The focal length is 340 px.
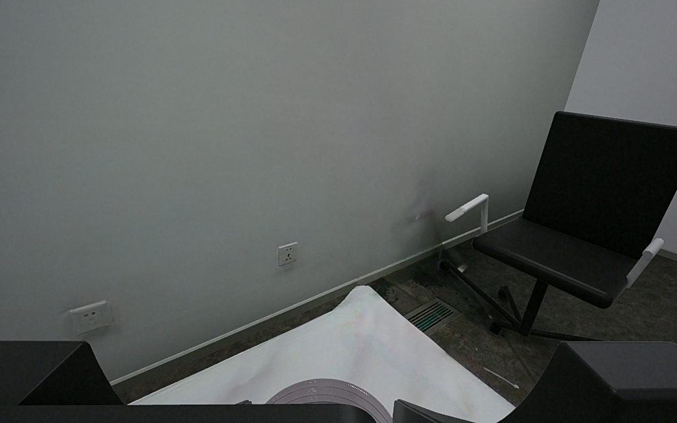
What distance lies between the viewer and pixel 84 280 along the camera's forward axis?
3.113 feet

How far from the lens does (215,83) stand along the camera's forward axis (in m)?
0.982

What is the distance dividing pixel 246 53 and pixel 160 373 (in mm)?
1120

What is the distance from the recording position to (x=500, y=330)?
4.903ft

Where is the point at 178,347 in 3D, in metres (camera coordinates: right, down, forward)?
(-0.575, 0.492, 1.220)

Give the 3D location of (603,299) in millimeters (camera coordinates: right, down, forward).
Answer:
(788, 263, 1008)

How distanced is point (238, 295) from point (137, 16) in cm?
94.0

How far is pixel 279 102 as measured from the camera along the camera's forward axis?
113.0 cm

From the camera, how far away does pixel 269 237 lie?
51.24 inches

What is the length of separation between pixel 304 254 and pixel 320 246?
8.4 cm

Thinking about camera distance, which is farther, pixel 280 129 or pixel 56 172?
pixel 280 129

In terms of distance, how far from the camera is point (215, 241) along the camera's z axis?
1.163 meters

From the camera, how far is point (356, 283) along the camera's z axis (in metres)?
1.746

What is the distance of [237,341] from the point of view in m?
1.371

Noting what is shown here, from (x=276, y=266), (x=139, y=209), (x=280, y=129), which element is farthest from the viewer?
(x=276, y=266)

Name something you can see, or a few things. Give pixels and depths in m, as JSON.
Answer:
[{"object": "office chair", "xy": [576, 200], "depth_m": 1.358}]

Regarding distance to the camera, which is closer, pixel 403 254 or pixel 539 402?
pixel 539 402

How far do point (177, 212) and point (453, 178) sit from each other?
1526 millimetres
